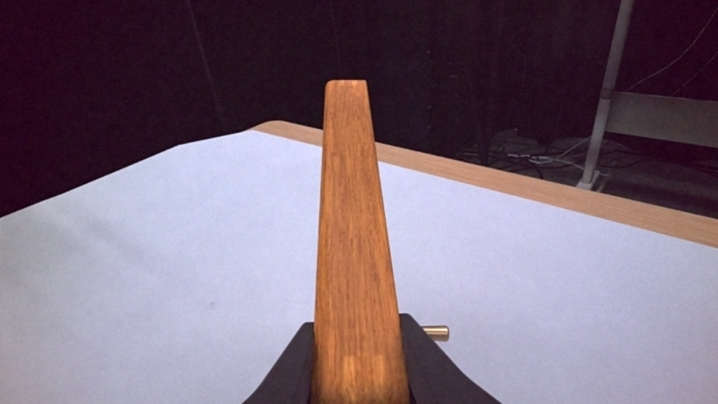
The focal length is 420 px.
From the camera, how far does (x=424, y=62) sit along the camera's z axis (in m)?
1.82

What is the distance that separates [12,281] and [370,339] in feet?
1.57

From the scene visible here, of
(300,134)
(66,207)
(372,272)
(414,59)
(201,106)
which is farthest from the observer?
(414,59)

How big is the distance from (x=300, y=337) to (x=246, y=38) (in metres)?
2.00

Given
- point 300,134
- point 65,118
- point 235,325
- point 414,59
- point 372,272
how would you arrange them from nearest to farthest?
point 372,272 → point 235,325 → point 300,134 → point 65,118 → point 414,59

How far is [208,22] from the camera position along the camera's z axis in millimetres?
1757

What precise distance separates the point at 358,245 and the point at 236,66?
6.407 feet

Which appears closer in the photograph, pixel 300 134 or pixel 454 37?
pixel 300 134

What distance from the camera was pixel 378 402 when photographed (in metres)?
0.09

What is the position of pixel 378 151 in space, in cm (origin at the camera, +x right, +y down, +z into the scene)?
(3.2, -8.0, 67.2)

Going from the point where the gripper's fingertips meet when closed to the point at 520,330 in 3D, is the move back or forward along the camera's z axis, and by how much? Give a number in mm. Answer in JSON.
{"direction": "forward", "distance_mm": 204}

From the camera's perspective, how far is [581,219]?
16.81 inches

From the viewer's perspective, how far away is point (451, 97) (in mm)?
1912

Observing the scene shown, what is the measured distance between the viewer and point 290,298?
0.37m

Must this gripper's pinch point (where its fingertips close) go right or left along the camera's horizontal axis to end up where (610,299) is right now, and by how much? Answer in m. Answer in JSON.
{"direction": "right", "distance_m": 0.200}

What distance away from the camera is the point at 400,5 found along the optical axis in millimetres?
1780

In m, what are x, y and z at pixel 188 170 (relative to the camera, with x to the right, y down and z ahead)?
(-0.250, -0.046, 0.614)

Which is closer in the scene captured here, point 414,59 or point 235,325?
point 235,325

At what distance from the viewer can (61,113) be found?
4.668 ft

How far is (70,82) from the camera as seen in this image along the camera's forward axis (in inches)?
55.33

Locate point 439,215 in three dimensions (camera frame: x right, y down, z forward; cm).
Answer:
(8.8, 1.5, 45.6)

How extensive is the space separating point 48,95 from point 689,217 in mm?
1705

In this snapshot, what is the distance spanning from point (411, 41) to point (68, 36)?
50.03 inches

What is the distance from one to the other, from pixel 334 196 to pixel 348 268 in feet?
0.10

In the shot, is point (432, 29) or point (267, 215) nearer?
point (267, 215)

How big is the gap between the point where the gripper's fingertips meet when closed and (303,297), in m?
0.26

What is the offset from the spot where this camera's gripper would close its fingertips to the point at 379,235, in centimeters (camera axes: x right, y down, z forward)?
(0.7, -2.6, 1.3)
